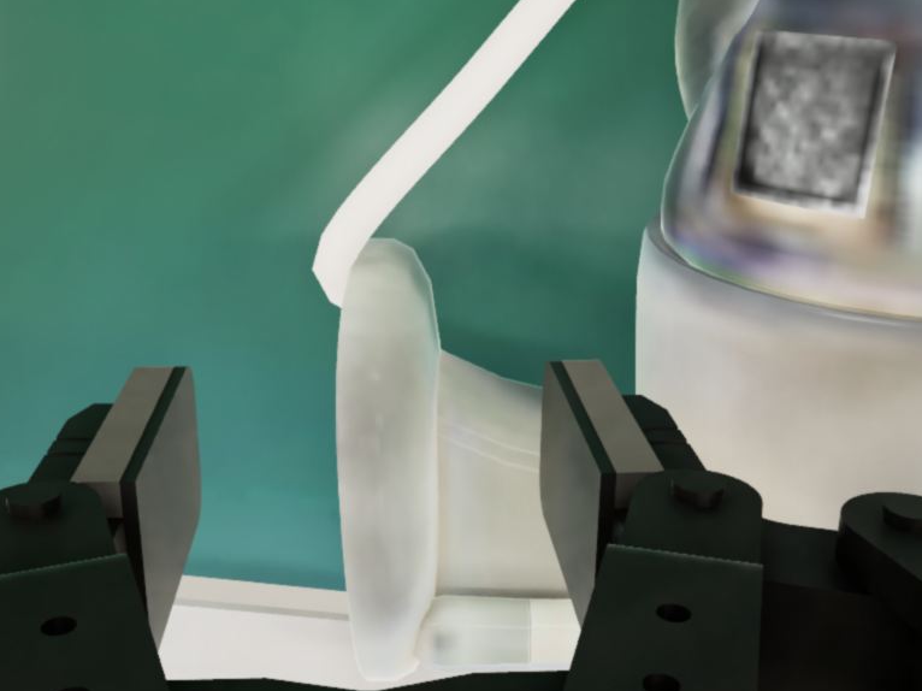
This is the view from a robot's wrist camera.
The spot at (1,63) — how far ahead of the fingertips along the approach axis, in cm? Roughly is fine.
9 cm

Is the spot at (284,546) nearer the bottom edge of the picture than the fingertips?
yes

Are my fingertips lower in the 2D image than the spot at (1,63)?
yes

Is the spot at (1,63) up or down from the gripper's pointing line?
up

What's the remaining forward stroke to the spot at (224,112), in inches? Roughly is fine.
4 in

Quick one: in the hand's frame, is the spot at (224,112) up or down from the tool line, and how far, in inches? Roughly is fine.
1 in up

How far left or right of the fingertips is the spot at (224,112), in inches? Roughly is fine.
1 in to the left

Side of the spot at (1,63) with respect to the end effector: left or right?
left

